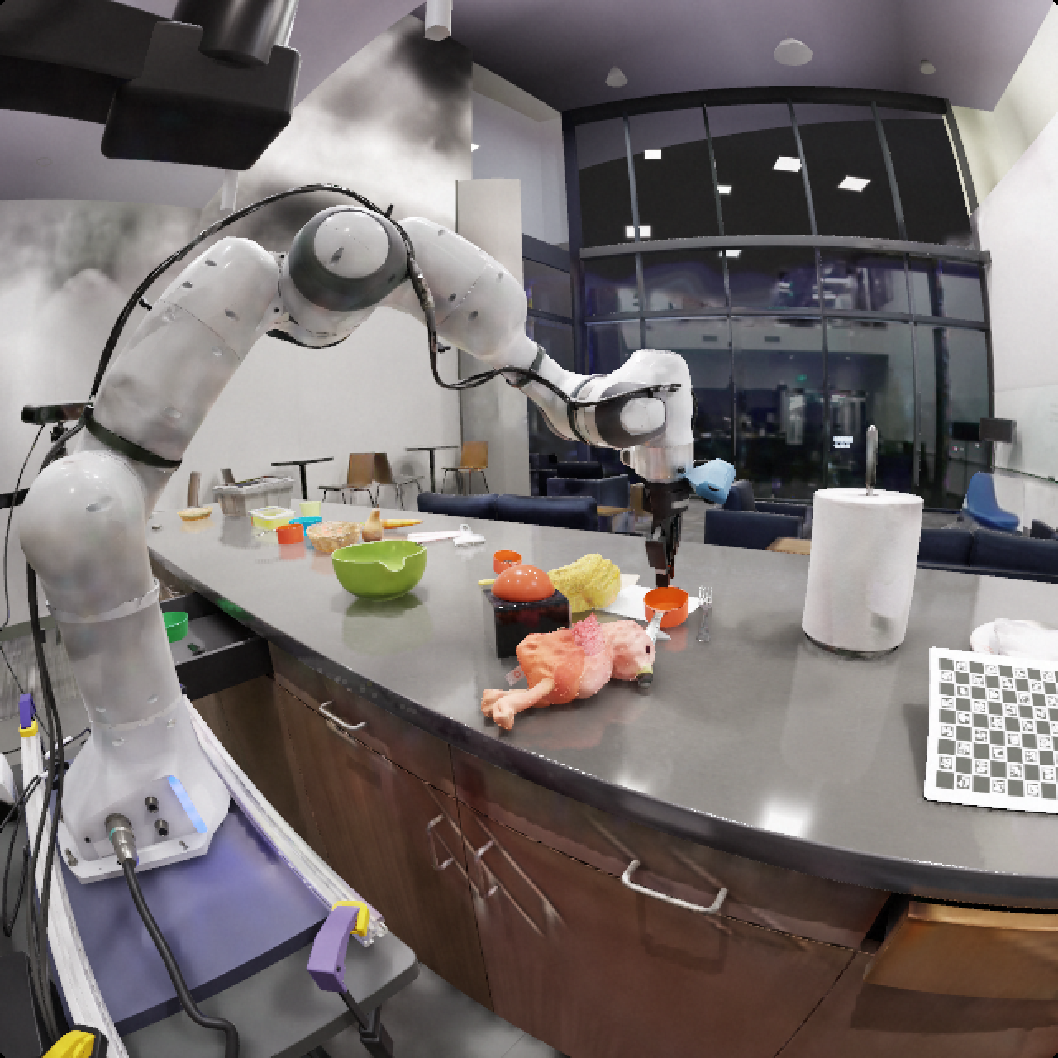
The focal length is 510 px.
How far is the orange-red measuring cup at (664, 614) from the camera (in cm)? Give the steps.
True size: about 6.8 cm
Endpoints: (644, 617), (687, 611)
Apparent size = sqrt((687 - 644)^2 + (617 - 611)^2) = 43 px
Distance = focal length * true size / apparent size = 510 * 6.8 / 43 = 80.7 cm
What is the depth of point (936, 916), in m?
0.228
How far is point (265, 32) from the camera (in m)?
0.073
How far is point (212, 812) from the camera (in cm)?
40.5
